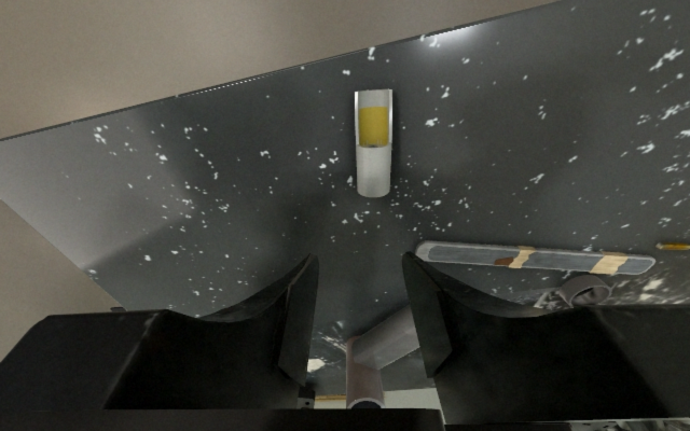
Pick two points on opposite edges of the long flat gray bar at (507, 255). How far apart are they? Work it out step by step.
Actual size ≈ 20.1 cm
Edges: (415, 250), (652, 265)
Size in pixels = √((652 - 415)² + (265 - 250)²) = 237 px
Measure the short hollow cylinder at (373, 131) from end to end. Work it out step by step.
Actual size ≈ 6.1 cm
Edges: (373, 89), (373, 197)
Size in pixels = 197 - 89 = 108 px
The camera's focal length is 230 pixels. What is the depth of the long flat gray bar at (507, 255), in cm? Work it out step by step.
Depth = focal length × actual size / size in pixels = 230 × 20.1 / 237 = 19.5 cm
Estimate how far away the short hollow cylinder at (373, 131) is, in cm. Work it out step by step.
Depth = focal length × actual size / size in pixels = 230 × 6.1 / 108 = 13.0 cm
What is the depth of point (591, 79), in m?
0.126
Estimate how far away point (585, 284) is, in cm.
19.9
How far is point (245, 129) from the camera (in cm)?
14.3
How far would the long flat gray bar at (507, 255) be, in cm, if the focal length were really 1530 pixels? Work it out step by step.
Depth = focal length × actual size / size in pixels = 1530 × 20.1 / 237 = 129.8 cm
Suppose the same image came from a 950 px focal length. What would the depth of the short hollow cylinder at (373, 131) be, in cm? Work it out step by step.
Depth = focal length × actual size / size in pixels = 950 × 6.1 / 108 = 53.7 cm
